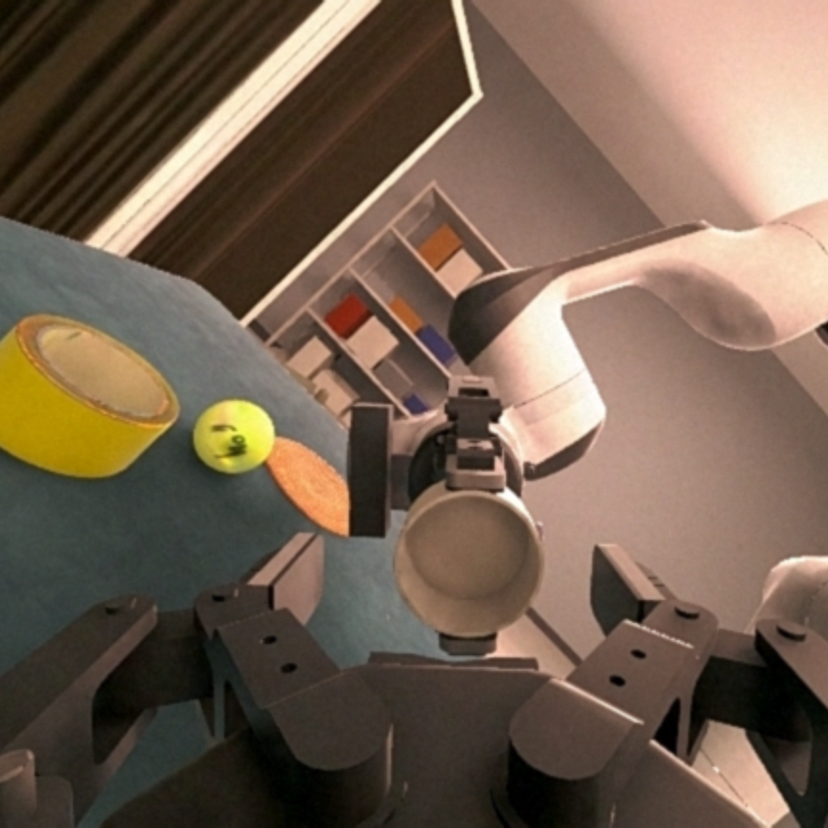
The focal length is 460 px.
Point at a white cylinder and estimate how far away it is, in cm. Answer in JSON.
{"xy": [476, 583], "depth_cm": 19.0}
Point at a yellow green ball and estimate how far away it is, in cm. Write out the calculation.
Location: (221, 432)
Edges: (233, 401), (233, 473)
Span in the image = 473 - 401 = 72 px
True span ≈ 6.3 cm
Distance = focal length · true span / span in the image = 460 · 6.3 / 72 = 40.2 cm
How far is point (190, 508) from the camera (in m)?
0.35
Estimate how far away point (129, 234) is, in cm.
85.9
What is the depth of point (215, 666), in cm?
8.1
